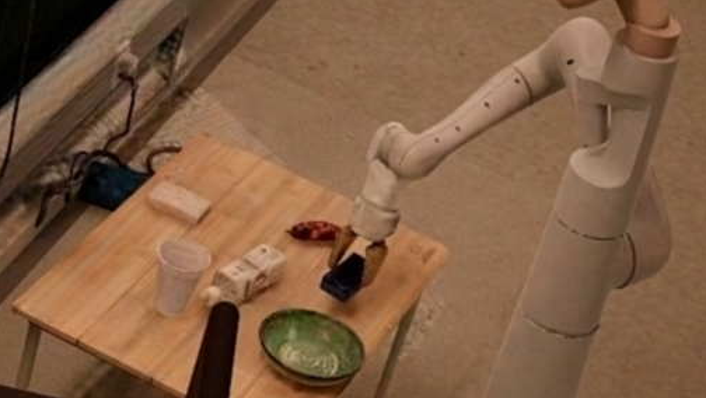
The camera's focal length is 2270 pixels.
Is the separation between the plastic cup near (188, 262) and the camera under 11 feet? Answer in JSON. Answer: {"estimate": false}
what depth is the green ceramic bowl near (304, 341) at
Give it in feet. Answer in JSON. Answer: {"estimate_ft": 14.1}
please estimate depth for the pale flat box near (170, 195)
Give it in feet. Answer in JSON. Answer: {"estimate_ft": 15.0}
